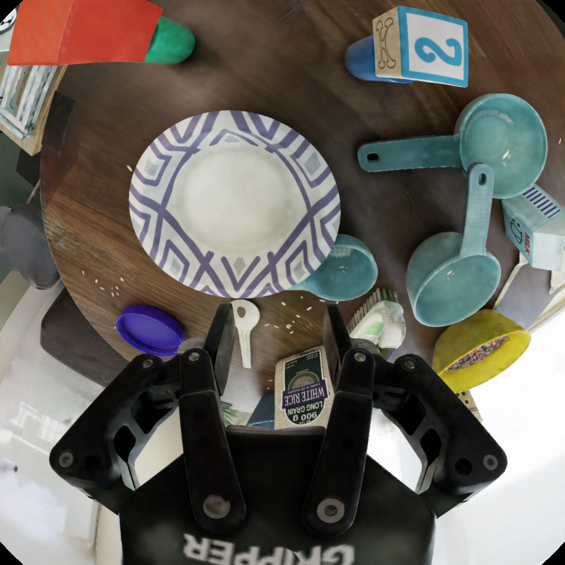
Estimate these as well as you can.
Q1. Find the depth of the teal measuring cup near (449, 292).
A1. Somewhere near 240 mm.

Q2. depth check: the surface at (518, 126) vs the off-white spoon near (245, 324), which is farther
A2. The off-white spoon near (245, 324) is the farther one.

Q3. Compute the depth of the wooden letter block near (408, 43) in camera coordinates.
A3. Looks like 57 mm.

